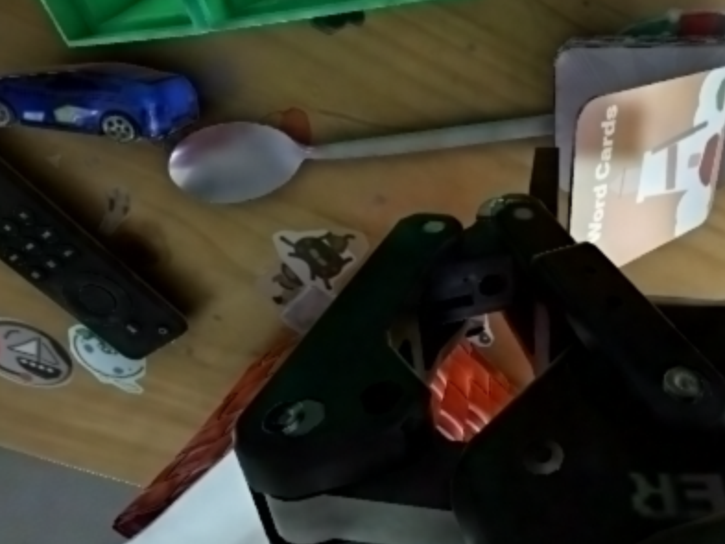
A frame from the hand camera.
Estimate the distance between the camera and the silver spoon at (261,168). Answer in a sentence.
From where the picture was taken, the silver spoon at (261,168) is about 10.7 in away.

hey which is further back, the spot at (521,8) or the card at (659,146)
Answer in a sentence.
Between the card at (659,146) and the spot at (521,8), the one that lies farther from the camera is the spot at (521,8).

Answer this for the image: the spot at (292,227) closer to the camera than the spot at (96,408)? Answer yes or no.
Yes.

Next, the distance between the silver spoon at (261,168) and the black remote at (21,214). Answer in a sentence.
The silver spoon at (261,168) and the black remote at (21,214) sit about 4.2 in from each other.

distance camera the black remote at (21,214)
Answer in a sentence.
The black remote at (21,214) sits 12.4 in from the camera.

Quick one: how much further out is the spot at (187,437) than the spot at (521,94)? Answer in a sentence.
With the spot at (521,94) set to zero depth, the spot at (187,437) sits at 7.7 in.

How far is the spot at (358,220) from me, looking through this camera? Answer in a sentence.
Measured from the camera, the spot at (358,220) is 10.9 in away.

